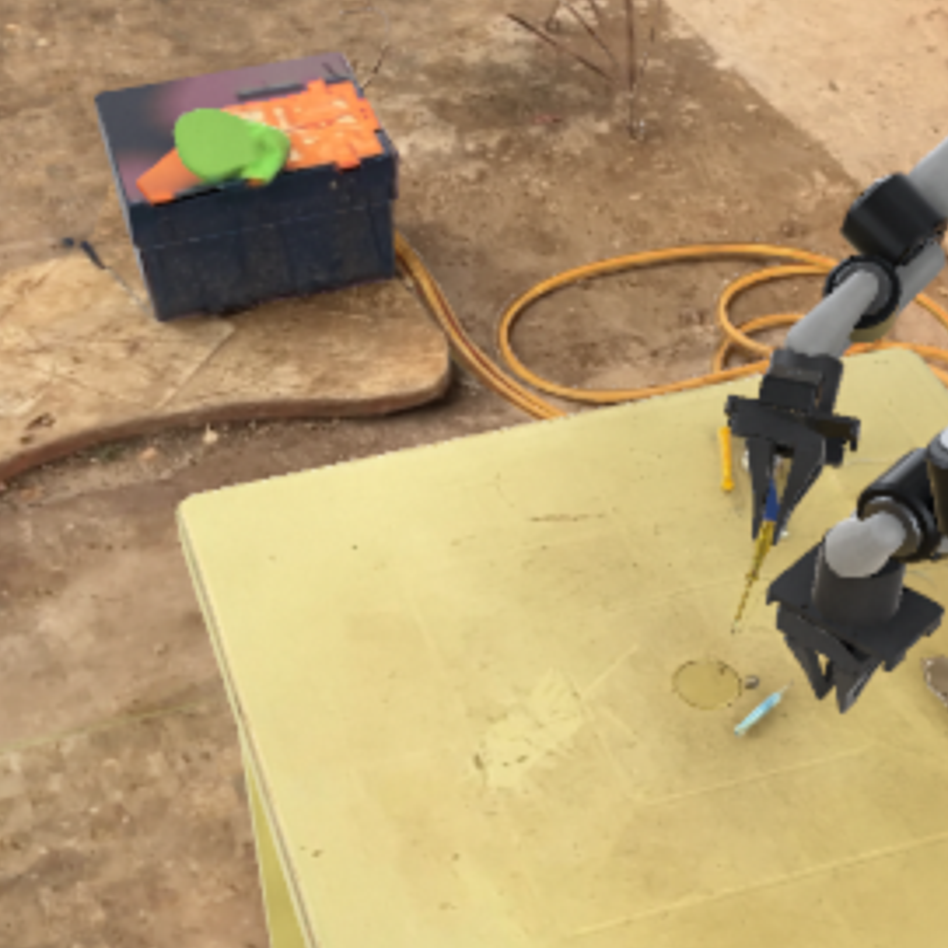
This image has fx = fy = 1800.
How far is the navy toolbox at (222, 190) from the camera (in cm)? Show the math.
Actual span ≈ 42.9 cm
Endpoints: (123, 208), (401, 159)
Span in pixels = √((401 − 123)² + (208 − 159)²) = 282 px
Distance = focal length × actual span ÷ span in pixels = 1800 × 42.9 ÷ 282 = 273.8 cm
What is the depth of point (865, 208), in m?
1.366
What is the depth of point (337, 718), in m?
1.337
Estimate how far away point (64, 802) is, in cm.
217.3
